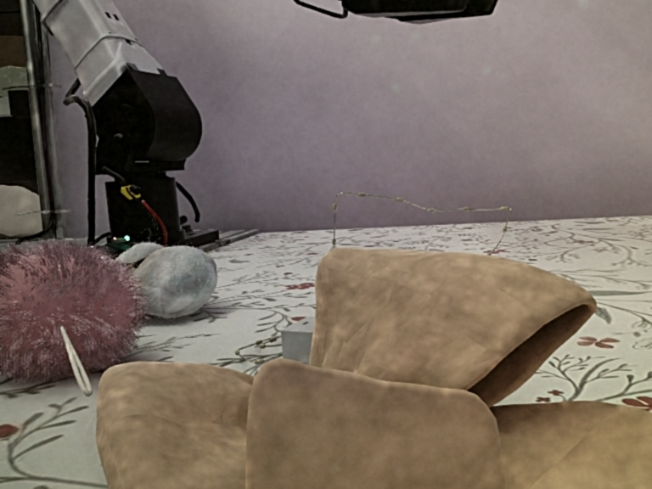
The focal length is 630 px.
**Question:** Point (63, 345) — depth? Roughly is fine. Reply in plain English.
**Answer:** Estimated at 20cm.

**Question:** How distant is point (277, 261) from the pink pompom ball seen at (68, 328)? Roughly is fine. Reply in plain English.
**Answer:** Approximately 27cm.

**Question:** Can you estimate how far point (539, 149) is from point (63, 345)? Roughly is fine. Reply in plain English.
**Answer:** They're about 62cm apart.

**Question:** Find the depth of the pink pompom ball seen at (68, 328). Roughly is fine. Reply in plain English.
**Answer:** It's about 20cm away.

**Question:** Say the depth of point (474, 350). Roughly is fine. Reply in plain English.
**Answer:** It's roughly 11cm from the lens.

